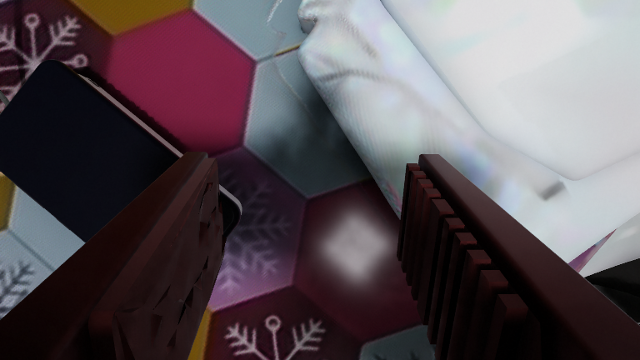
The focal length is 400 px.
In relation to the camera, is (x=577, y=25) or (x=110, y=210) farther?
(x=110, y=210)

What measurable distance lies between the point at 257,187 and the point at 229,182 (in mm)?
19

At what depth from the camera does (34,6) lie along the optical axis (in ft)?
0.893

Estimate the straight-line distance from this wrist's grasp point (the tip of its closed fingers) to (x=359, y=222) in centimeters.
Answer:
18.3

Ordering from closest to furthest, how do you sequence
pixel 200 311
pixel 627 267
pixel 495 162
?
pixel 200 311
pixel 495 162
pixel 627 267

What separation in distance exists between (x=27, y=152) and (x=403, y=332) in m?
0.250

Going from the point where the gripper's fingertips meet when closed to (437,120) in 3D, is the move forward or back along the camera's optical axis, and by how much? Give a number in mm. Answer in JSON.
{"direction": "forward", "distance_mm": 143}

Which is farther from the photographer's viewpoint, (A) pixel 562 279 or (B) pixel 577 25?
(B) pixel 577 25

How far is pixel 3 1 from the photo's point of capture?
27.3 cm

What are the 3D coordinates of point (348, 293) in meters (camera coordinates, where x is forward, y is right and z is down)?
(0.257, 0.019, 0.074)

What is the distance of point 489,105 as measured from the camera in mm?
207

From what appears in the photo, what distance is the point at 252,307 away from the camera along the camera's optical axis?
26.0cm

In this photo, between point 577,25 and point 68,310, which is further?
point 577,25

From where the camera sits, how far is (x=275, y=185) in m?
0.261

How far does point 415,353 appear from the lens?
0.835 feet

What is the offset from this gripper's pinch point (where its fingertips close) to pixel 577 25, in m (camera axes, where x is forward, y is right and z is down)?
(0.107, 0.121, -0.077)

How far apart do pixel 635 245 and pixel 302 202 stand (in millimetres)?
238

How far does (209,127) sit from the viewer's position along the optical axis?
0.264 m

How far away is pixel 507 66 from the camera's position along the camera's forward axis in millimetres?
197

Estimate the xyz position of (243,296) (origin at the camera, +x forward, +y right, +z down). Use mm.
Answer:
(260, -50, 76)

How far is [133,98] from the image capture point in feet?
0.877

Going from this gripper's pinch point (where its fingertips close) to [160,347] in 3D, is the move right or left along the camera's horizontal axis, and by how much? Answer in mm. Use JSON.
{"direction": "left", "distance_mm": 17}

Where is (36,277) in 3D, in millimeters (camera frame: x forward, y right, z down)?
(267, -191, 66)

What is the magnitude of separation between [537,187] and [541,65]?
0.221 feet

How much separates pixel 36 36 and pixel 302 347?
0.276 m

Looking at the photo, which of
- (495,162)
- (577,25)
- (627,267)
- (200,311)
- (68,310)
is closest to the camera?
(68,310)

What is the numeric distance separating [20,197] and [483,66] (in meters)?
0.302
